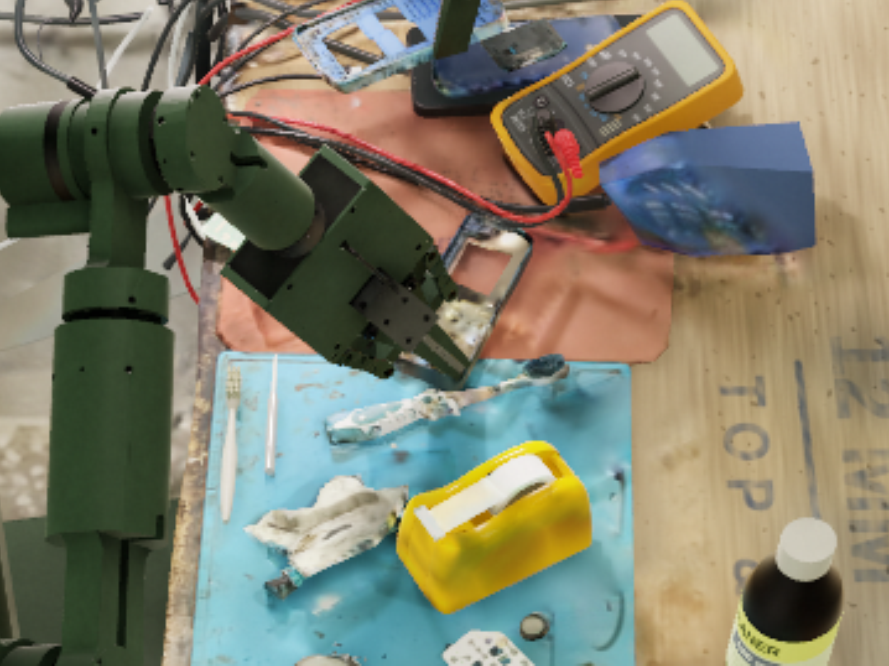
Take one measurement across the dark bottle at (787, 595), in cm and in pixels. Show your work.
Actual size ≈ 5.2 cm
Edges: (745, 585), (841, 609)
Size in pixels = √((841 − 745)² + (609 − 585)²) = 99 px
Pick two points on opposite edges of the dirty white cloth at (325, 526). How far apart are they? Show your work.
Actual size ≈ 8.7 cm
Edges: (275, 554), (403, 485)
Size in pixels = √((403 − 275)² + (554 − 485)²) = 145 px
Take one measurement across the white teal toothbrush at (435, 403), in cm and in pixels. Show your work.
Actual size ≈ 15.3 cm
Edges: (326, 433), (569, 367)
Size in pixels = √((569 − 326)² + (433 − 367)²) = 252 px
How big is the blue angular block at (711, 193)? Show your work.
Actual size ≈ 12.3 cm
Edges: (611, 201), (814, 185)
Size in pixels = √((814 − 611)² + (201 − 185)²) = 204 px
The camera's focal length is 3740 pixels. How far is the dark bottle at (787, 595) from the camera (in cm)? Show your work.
Depth = focal length × actual size / size in pixels = 3740 × 5.2 / 99 = 196.4 cm
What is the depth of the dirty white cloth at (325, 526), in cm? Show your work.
Depth = focal length × actual size / size in pixels = 3740 × 8.7 / 145 = 224.4 cm
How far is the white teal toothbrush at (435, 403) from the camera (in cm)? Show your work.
Depth = focal length × actual size / size in pixels = 3740 × 15.3 / 252 = 227.1 cm
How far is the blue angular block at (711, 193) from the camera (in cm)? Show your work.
Depth = focal length × actual size / size in pixels = 3740 × 12.3 / 204 = 225.5 cm
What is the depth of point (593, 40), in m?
2.405
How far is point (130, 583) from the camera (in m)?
1.890
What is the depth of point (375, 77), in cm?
232.0
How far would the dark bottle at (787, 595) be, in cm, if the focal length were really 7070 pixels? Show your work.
Depth = focal length × actual size / size in pixels = 7070 × 5.2 / 99 = 371.4 cm
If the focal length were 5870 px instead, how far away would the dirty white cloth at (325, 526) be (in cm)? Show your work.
Depth = focal length × actual size / size in pixels = 5870 × 8.7 / 145 = 352.2 cm
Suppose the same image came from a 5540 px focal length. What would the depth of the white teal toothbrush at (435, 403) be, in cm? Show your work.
Depth = focal length × actual size / size in pixels = 5540 × 15.3 / 252 = 336.4 cm
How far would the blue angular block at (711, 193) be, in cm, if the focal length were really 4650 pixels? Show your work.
Depth = focal length × actual size / size in pixels = 4650 × 12.3 / 204 = 280.4 cm
